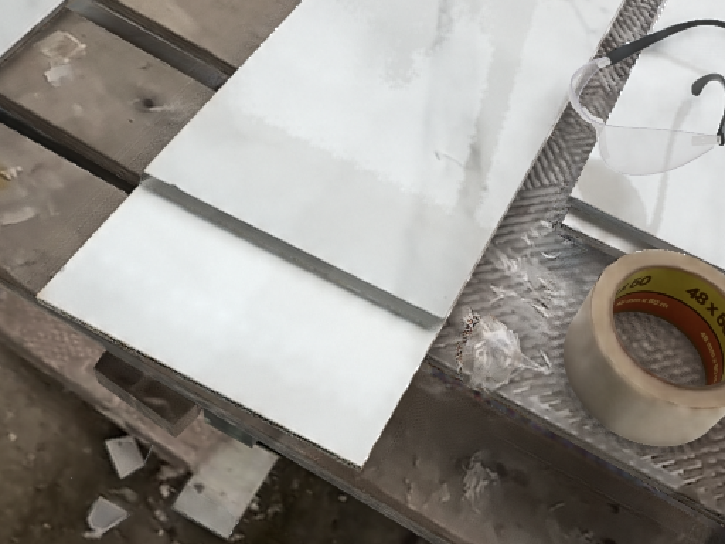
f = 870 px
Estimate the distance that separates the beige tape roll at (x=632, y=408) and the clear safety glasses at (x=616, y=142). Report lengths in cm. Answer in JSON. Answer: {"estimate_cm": 17.1}
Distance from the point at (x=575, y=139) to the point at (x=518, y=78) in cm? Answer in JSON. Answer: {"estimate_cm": 5.9}
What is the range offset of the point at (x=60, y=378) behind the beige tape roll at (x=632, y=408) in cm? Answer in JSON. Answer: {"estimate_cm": 93.9}
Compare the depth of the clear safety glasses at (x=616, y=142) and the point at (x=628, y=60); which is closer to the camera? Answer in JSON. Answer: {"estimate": "clear safety glasses at (x=616, y=142)"}
